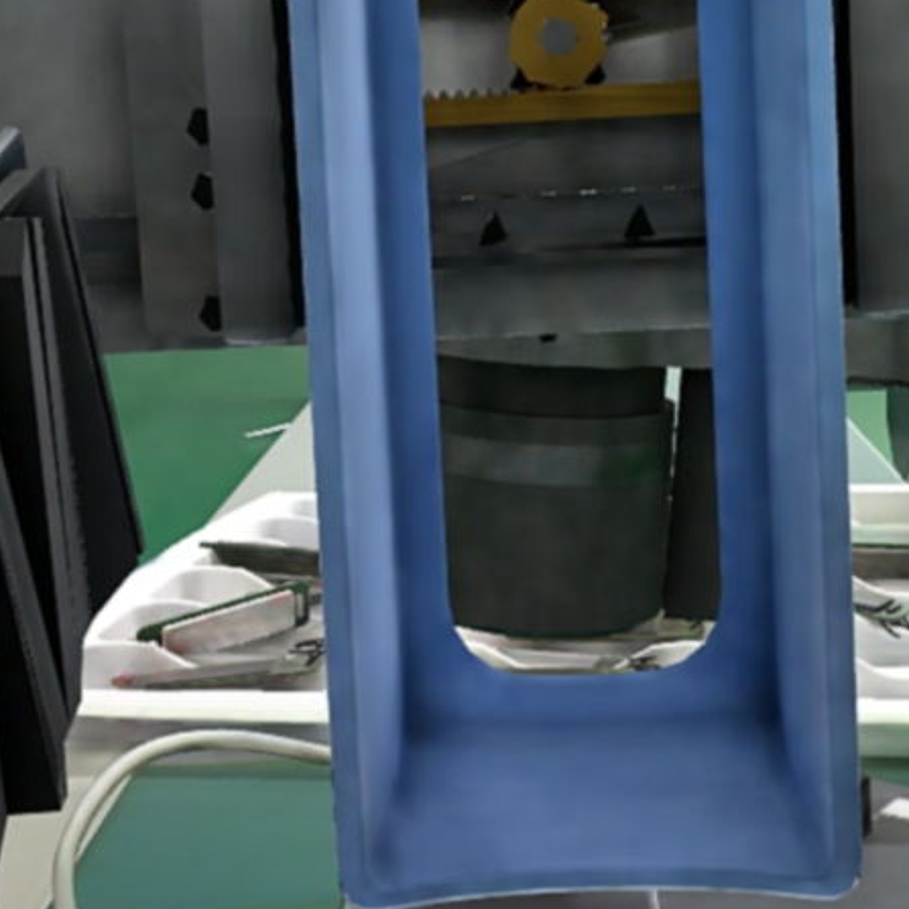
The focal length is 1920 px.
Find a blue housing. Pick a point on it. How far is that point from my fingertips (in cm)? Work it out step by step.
Where the fingertips would meet: pixel (547, 317), depth ≈ 8.6 cm
Blue housing: pixel (468, 785), depth ≈ 11.4 cm
Forward = object depth − fingertip depth = 11.4 − 8.6 = 2.8 cm
Right of the fingertips ≈ -0.3 cm
Down from the fingertips ≈ 2.8 cm
Distance = √(forward² + right² + down²) = √(2.8² + (-0.3)² + 2.8²) = 4.0 cm
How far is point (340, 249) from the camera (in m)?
0.099
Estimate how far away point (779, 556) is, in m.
0.113
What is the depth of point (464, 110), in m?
0.195
